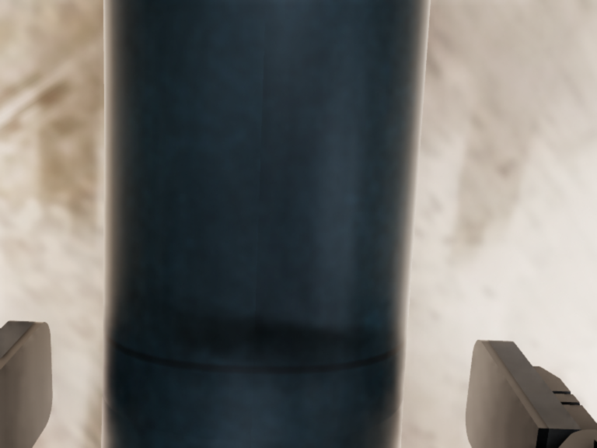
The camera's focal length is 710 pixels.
Can you confirm the point at (462, 403) lies to the right of the end effector?
Answer: yes
Hey, is the hand aimed at the point at (574, 151) to within about 0.05 m?
Answer: no
Shift needed to aim at the point at (529, 190), excluding any forward motion?
Answer: right 0.064 m, up 0.031 m
I'm the arm. In my wrist camera, how far is the point at (462, 403) above or below where I'm pointing?
Answer: down 0.025 m
